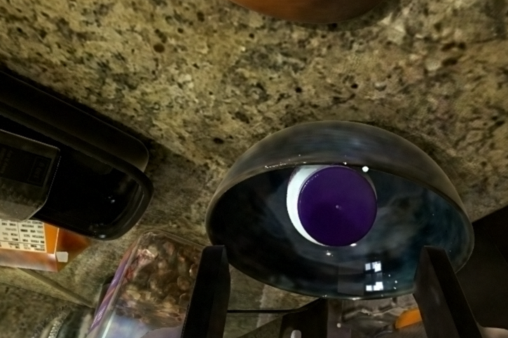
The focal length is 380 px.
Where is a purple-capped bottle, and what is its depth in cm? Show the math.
Position in the image: (324, 205)
Edge pixels: (332, 164), (332, 246)
Size in pixels = 246 - 164 = 82 px
Actual size ≈ 4.0 cm
Depth = focal length * actual size / size in pixels = 380 * 4.0 / 82 = 18.5 cm
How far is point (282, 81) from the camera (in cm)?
25.0
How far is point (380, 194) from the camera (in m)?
0.310
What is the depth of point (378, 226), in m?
0.340
